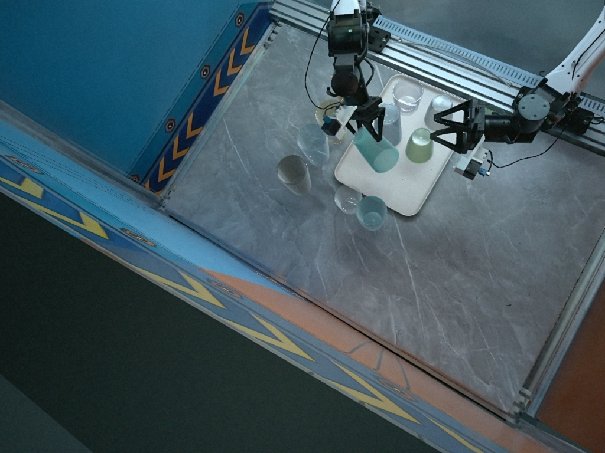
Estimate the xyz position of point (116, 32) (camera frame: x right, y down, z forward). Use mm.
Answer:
(-420, -440, 1011)

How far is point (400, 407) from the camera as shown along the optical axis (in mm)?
330

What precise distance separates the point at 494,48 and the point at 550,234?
572mm

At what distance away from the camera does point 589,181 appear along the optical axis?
3.872 ft

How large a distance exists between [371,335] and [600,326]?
0.532 meters

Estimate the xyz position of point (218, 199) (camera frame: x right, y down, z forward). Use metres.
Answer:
(-0.255, -0.084, 1.362)

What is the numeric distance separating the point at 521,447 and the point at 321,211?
0.860 m

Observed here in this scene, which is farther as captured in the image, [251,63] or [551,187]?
[251,63]

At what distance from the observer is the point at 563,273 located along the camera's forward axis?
1.140 metres

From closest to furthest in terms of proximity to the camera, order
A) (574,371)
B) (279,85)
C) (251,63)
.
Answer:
(574,371) → (279,85) → (251,63)

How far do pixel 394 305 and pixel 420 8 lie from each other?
920 millimetres

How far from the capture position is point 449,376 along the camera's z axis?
1.132 meters

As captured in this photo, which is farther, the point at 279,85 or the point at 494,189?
the point at 279,85

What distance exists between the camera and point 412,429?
0.899ft

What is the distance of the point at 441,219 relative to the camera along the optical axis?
1.225m

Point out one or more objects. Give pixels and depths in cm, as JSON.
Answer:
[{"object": "grey glass", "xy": [287, 168], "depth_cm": 125.5}, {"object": "clear blue glass", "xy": [315, 136], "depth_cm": 127.5}, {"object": "small colourless glass", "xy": [345, 202], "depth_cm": 127.5}, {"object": "teal glass", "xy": [384, 153], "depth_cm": 111.5}, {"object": "green glass", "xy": [418, 151], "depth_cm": 120.5}]

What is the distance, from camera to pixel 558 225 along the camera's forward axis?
1168 mm

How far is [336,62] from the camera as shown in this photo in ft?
3.088
